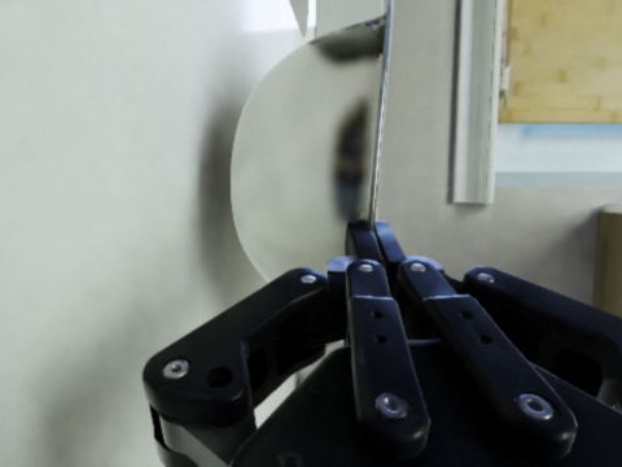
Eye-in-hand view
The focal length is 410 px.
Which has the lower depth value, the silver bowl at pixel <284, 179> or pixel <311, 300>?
pixel <311, 300>

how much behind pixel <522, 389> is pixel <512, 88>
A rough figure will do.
24 inches

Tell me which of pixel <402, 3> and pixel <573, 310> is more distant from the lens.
pixel <402, 3>

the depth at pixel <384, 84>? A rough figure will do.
6 inches

